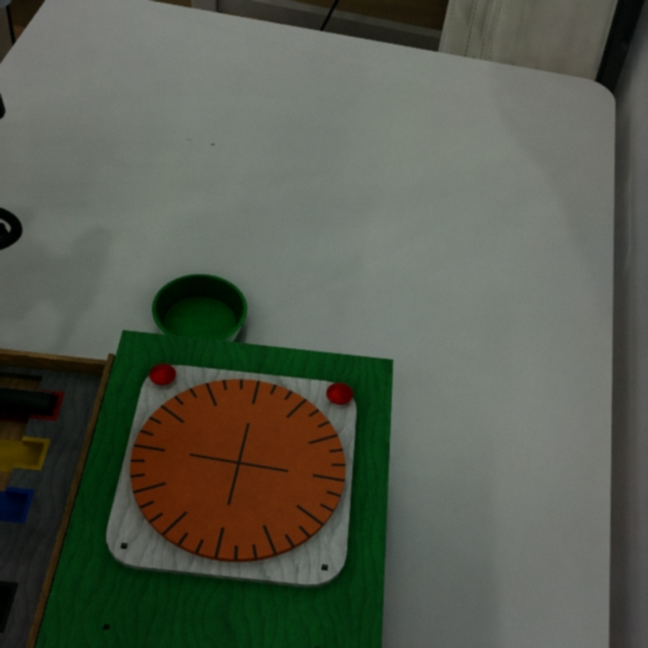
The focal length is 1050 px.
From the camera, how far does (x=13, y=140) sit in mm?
937

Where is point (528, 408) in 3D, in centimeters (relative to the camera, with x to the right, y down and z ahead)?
(15.2, 6.3, 78.0)

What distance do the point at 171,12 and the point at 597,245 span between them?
50.8 cm

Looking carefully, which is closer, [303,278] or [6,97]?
[303,278]

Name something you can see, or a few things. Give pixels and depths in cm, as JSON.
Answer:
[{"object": "orange disc", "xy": [244, 497], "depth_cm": 57.0}, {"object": "pin", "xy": [339, 392], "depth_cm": 62.1}]

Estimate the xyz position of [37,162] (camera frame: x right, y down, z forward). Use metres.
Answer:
(-0.251, -0.142, 0.920)

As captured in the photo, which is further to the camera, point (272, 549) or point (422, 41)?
point (422, 41)

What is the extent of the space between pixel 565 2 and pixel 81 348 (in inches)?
23.20

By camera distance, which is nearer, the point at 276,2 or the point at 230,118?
the point at 230,118

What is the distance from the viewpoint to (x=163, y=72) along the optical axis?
1022 mm

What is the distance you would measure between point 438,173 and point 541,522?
365mm

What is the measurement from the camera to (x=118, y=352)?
25.19 inches

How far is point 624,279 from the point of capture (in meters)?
0.93

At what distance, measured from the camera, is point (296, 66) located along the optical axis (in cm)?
104.7

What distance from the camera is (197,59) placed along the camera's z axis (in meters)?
1.04

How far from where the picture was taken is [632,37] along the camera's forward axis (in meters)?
1.14

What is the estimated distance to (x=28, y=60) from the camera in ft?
3.34

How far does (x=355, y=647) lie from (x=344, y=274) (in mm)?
389
